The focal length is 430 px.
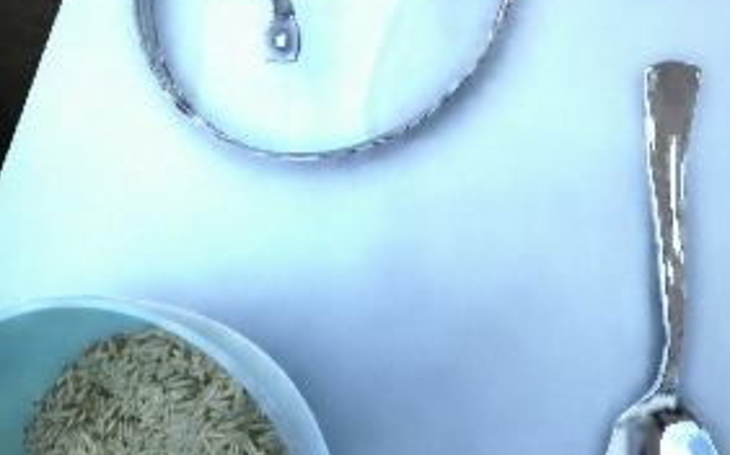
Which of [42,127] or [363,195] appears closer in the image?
[363,195]

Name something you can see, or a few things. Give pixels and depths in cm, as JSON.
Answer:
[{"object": "light blue bowl", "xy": [24, 345], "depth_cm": 13.9}, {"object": "silver spoon", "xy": [632, 453], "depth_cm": 16.4}]

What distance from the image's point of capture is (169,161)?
0.193m

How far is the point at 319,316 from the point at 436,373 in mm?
52

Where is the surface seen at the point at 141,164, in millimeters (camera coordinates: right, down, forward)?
(-109, -31, 195)

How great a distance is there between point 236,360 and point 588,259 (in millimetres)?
134

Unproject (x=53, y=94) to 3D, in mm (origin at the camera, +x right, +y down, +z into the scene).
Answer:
(-161, -69, 203)

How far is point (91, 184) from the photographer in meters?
0.198

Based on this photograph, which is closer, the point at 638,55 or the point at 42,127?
the point at 638,55

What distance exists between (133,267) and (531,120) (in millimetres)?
187

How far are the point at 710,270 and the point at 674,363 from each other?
0.123 feet

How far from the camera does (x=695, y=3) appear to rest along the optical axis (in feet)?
0.552

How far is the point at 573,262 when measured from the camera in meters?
0.171

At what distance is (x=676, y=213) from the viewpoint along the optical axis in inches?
6.37

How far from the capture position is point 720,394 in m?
0.165

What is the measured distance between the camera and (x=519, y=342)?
0.173 metres

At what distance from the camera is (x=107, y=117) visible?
19.8 cm

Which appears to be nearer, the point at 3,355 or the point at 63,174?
the point at 3,355
